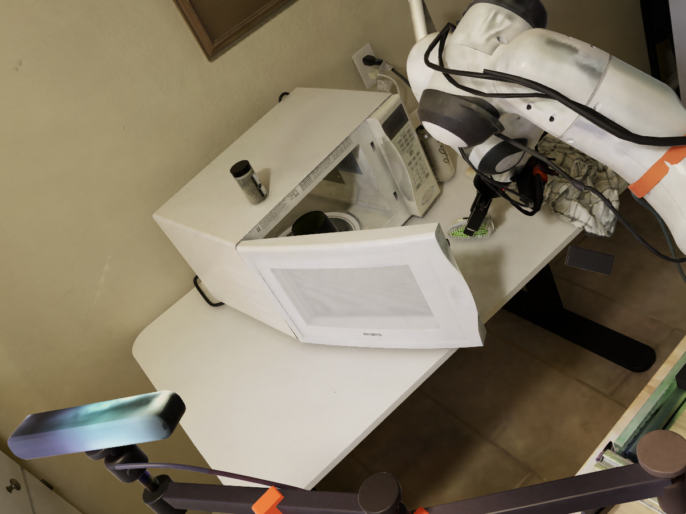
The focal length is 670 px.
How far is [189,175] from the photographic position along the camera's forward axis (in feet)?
5.753

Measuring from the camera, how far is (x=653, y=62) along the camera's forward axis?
2.584 metres

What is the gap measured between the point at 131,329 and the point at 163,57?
28.12 inches

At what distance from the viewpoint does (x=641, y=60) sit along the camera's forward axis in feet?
8.940

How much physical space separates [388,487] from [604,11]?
96.92 inches

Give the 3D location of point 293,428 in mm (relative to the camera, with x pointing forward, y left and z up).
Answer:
(1326, 97, -340)

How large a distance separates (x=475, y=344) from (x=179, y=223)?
27.18 inches

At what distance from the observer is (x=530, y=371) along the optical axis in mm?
2114

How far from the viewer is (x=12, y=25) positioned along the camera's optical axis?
4.657 ft

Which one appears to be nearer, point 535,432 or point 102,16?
point 102,16

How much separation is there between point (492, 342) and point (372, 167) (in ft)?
3.215

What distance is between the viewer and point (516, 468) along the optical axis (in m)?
1.896

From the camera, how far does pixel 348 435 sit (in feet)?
4.128

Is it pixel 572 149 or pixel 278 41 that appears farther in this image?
pixel 278 41

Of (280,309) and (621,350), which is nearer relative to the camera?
(280,309)

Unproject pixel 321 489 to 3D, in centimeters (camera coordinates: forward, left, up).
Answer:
(211.2, 6.9, -73.5)

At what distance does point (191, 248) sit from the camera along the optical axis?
60.64 inches
